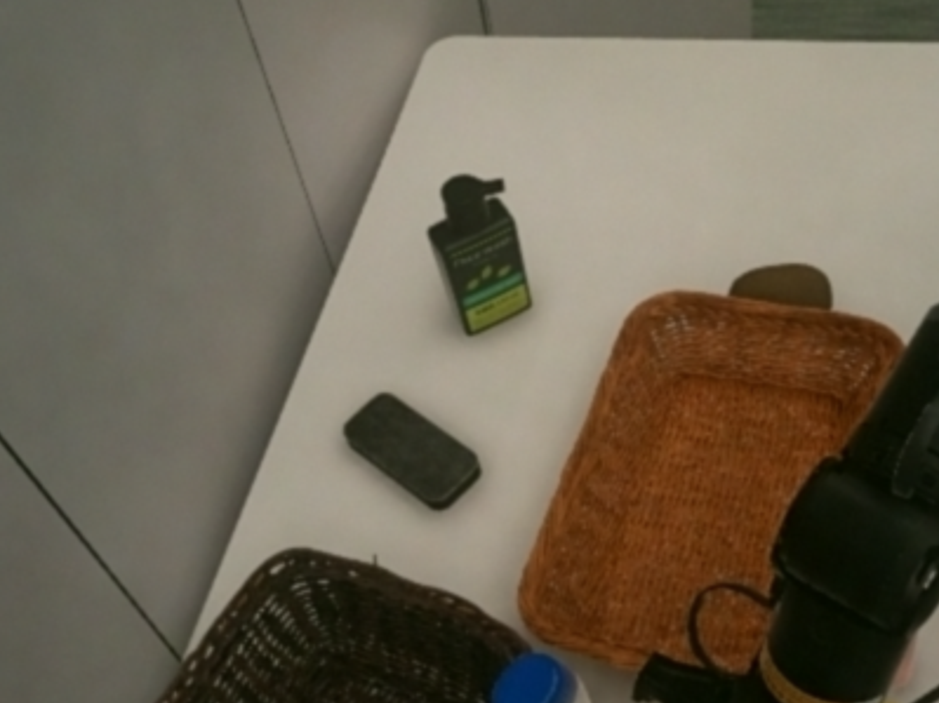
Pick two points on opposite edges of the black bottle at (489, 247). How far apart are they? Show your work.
Real span: about 6.6 cm
Edge pixels: (438, 263), (520, 239)
Apparent span = sqrt((520 - 438)^2 + (263 - 239)^2) = 85 px
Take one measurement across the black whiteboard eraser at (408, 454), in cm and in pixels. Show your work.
Real span: about 5.3 cm
Edge pixels: (390, 479), (433, 423)
Apparent span = sqrt((433 - 390)^2 + (479 - 423)^2) = 71 px
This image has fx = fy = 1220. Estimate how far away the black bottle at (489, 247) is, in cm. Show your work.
Depth = focal length * real span / apparent span = 1220 * 6.6 / 85 = 94.7 cm
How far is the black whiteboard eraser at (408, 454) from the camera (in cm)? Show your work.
Depth = focal length * real span / apparent span = 1220 * 5.3 / 71 = 91.1 cm
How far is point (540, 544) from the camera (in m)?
0.788
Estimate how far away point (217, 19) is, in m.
0.858
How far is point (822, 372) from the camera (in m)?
0.884
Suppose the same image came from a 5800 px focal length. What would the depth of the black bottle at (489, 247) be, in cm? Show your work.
Depth = focal length * real span / apparent span = 5800 * 6.6 / 85 = 450.4 cm
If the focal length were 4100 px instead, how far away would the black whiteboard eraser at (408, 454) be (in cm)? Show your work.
Depth = focal length * real span / apparent span = 4100 * 5.3 / 71 = 306.1 cm
